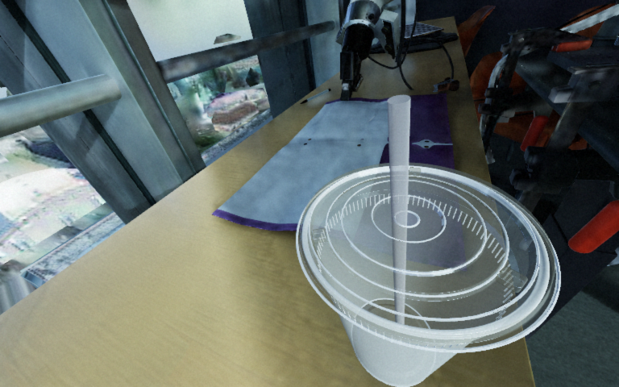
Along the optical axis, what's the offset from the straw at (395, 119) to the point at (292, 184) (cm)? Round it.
29 cm
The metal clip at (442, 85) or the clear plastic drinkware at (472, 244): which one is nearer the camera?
the clear plastic drinkware
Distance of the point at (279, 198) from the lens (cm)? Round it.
33 cm
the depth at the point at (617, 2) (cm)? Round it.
37 cm
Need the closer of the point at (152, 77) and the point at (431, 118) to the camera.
the point at (152, 77)
